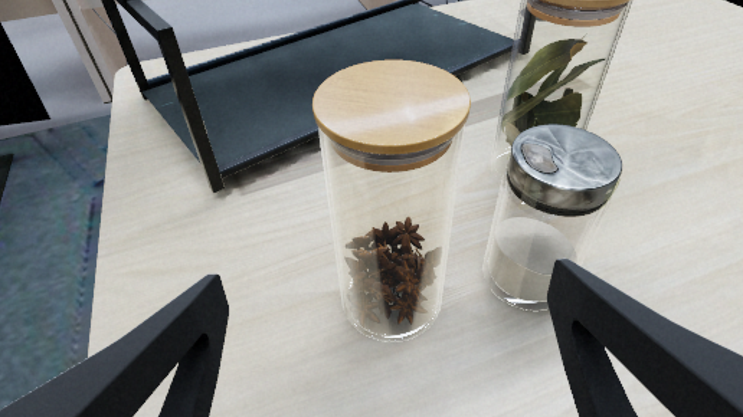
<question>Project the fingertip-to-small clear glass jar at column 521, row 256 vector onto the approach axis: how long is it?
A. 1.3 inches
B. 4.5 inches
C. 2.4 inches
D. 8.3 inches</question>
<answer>B.</answer>
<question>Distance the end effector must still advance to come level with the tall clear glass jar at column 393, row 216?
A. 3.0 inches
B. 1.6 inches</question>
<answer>A.</answer>
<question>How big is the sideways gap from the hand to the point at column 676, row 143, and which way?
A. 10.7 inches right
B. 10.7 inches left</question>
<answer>A.</answer>
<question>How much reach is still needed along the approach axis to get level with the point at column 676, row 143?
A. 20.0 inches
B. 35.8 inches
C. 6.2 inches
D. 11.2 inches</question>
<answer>D.</answer>
